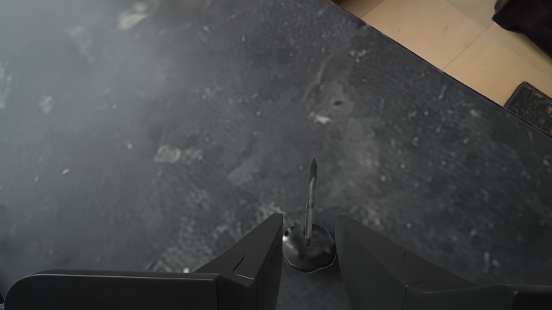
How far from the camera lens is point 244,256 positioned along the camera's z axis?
0.067 metres

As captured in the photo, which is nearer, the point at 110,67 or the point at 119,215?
the point at 119,215

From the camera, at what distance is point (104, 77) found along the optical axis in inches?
6.98

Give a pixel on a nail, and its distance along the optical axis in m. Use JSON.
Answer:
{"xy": [305, 255], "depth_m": 0.131}

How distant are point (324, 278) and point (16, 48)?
249 millimetres

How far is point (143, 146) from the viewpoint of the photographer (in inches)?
6.46

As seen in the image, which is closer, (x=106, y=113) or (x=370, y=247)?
(x=370, y=247)

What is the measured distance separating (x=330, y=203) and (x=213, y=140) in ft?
0.263

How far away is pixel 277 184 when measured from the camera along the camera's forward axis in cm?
15.8

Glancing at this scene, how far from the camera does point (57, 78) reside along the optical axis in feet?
0.581

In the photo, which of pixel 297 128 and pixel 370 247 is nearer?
pixel 370 247

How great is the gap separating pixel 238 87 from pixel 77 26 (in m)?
0.124

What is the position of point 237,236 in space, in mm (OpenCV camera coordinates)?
(-21, 45, 150)

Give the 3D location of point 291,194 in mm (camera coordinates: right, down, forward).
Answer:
(9, 23, 156)

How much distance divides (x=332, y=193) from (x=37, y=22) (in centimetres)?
23.4

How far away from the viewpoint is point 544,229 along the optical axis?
151mm

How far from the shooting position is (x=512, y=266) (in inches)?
5.73

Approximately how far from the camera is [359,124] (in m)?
0.168
